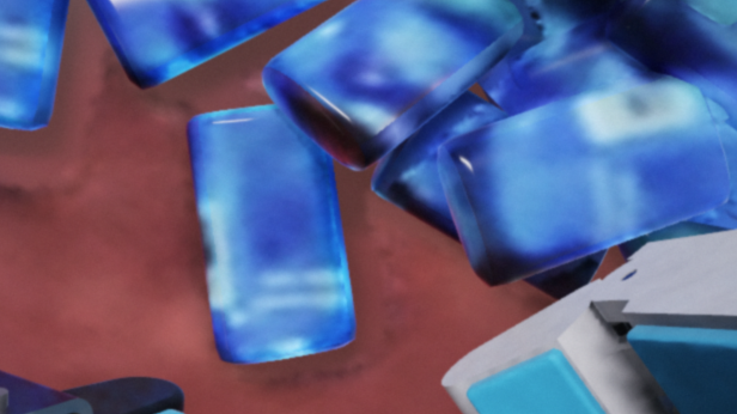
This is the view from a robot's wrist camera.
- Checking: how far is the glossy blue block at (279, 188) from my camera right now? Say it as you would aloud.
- twenty-one centimetres
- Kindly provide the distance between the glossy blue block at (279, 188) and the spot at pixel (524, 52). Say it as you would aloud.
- seven centimetres
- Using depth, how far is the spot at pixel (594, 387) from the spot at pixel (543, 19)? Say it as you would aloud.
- eleven centimetres
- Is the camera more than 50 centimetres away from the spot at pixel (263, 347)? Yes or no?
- no
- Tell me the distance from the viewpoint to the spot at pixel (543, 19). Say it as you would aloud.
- twenty-two centimetres
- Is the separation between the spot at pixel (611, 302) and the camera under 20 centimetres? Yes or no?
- yes
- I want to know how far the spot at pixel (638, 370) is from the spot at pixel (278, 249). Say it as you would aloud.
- ten centimetres
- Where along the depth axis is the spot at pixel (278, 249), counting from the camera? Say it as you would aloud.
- twenty-one centimetres
